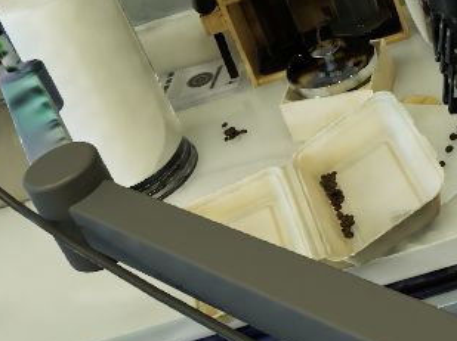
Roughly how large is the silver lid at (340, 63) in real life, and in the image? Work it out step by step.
Real span ≈ 12.4 cm
Endpoints: (288, 81), (375, 52)
Apparent span = √((375 − 288)² + (81 − 52)²) = 92 px
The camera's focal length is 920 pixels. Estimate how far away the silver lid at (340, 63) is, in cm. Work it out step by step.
Depth = focal length × real span ÷ apparent span = 920 × 12.4 ÷ 92 = 124.0 cm
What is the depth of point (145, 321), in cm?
103.3
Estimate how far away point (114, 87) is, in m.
1.156
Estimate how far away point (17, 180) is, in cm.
131.7
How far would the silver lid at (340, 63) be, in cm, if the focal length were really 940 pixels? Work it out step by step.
Depth = focal length × real span ÷ apparent span = 940 × 12.4 ÷ 92 = 126.7 cm
